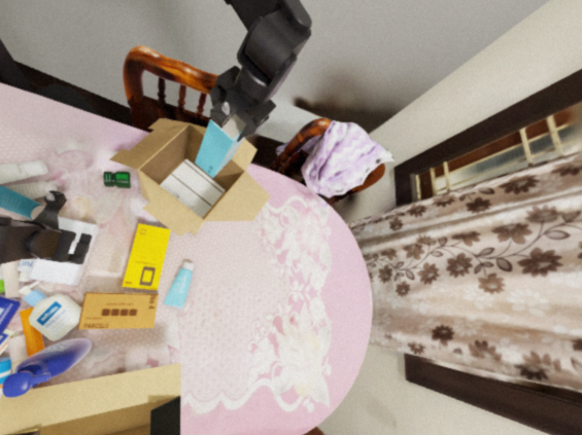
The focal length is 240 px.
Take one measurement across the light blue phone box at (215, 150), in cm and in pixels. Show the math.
Physical span ≈ 8.3 cm
Edges: (201, 144), (231, 158)
Apparent span = √((231 − 201)² + (158 − 144)²) = 33 px
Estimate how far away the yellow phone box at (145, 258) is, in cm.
64.4
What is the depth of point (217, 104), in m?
0.364
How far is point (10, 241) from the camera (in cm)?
35.6
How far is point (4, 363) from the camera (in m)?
0.515
